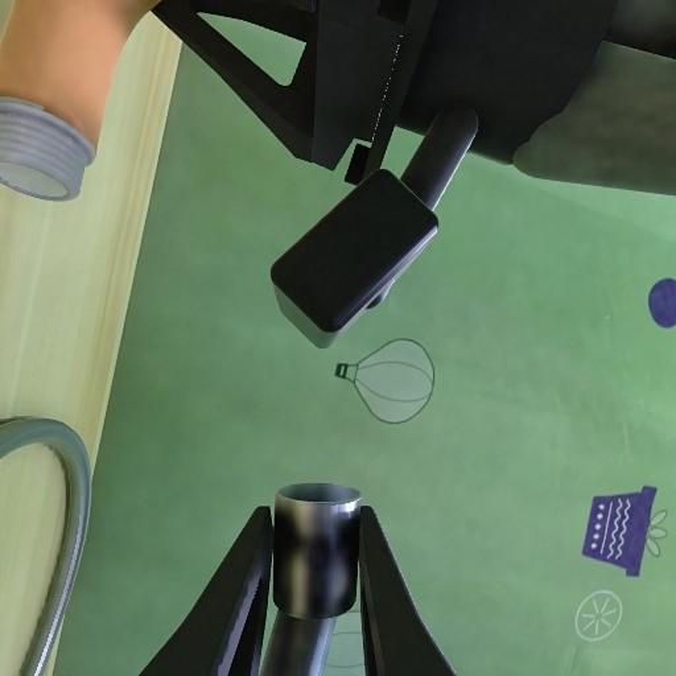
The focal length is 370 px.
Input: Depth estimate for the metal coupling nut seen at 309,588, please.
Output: 3.3 inches
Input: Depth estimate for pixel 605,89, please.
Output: 4.0 inches
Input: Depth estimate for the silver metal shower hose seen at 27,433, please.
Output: 7.9 inches
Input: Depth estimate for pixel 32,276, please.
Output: 7.9 inches
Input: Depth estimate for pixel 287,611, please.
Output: 3.3 inches
